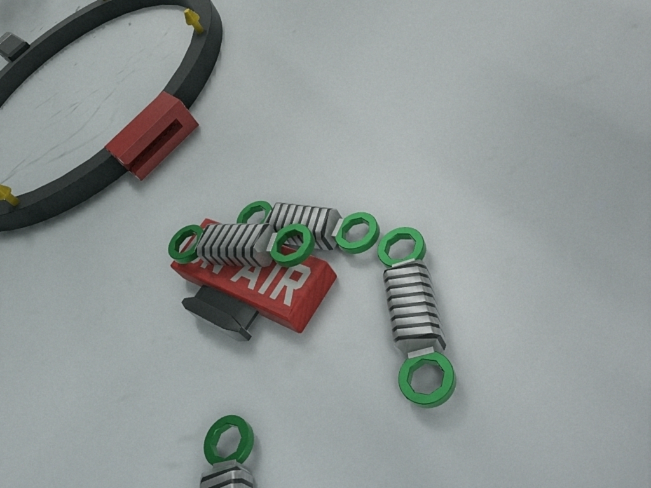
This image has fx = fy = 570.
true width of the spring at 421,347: 1.7 centimeters
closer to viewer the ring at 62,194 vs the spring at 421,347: The spring
